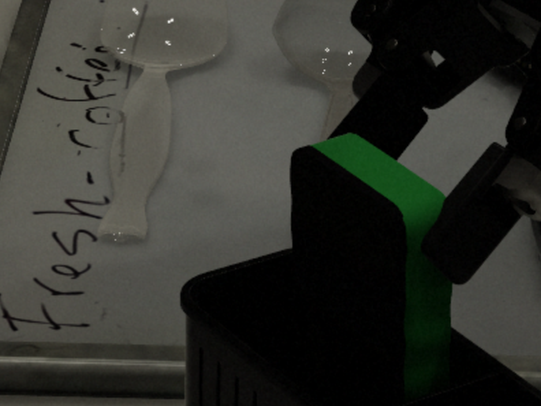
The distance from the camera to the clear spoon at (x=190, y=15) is 1.211 meters.
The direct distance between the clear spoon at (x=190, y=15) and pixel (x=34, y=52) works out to 0.073 meters.
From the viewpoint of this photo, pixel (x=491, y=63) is 0.801 meters away.
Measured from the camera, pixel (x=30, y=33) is 1.218 meters away.
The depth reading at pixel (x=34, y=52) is 1.207 meters.
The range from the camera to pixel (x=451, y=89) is 0.803 meters.
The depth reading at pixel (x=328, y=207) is 0.771 meters.
